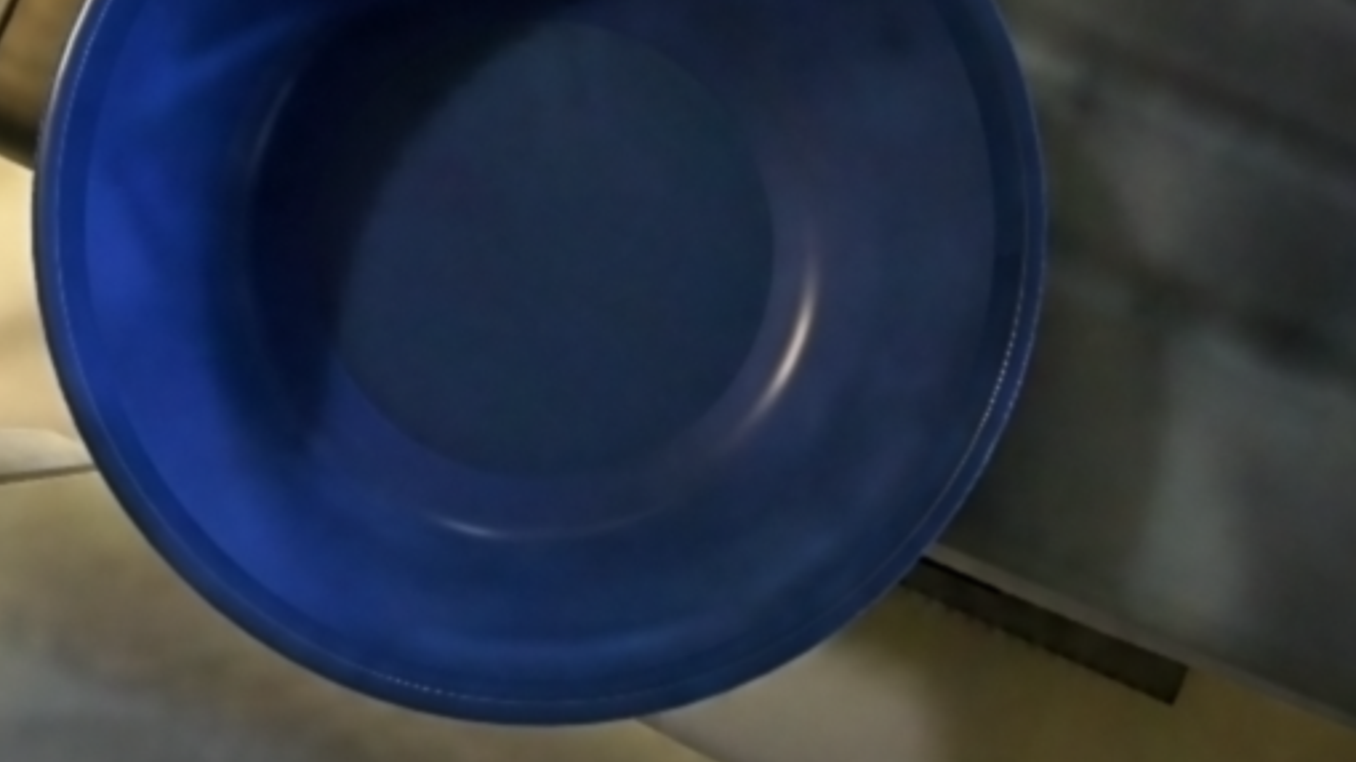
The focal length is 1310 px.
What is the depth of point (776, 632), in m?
0.152
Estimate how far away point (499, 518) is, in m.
0.184
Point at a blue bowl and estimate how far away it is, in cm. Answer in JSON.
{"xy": [424, 145], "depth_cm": 18.9}
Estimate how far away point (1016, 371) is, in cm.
15.3
